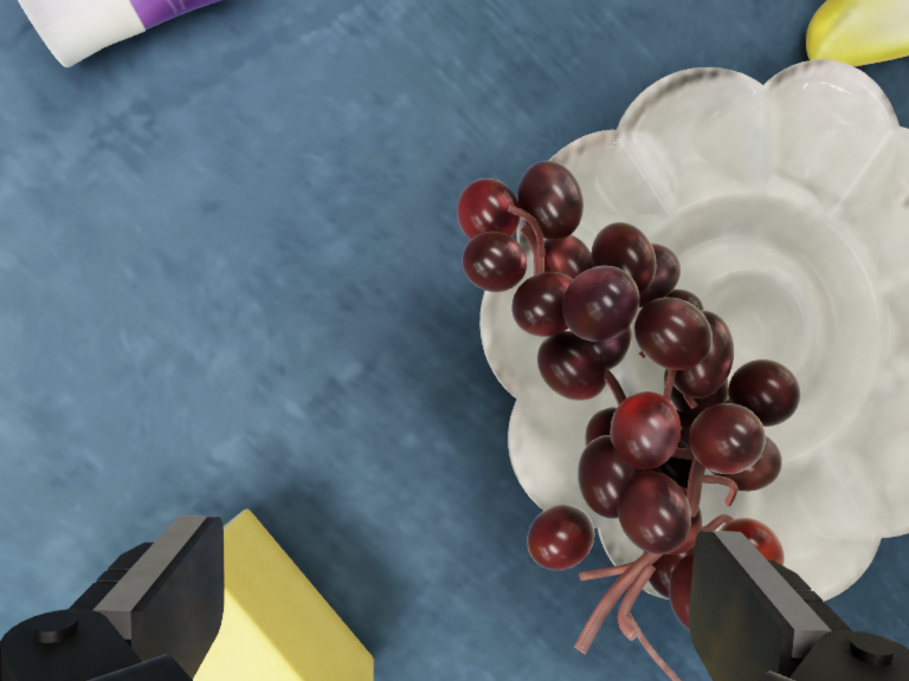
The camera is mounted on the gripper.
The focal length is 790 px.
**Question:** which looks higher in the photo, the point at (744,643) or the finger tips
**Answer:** the finger tips

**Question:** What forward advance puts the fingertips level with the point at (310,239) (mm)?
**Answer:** 135

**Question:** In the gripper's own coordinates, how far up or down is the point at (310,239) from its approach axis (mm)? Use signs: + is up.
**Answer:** 56

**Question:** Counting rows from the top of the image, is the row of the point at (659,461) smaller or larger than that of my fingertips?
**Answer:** smaller

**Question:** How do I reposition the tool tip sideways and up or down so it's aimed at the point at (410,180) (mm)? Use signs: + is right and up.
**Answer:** [-16, 77]

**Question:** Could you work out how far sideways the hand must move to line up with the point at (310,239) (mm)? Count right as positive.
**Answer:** -50

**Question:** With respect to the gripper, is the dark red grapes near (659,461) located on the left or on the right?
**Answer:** right

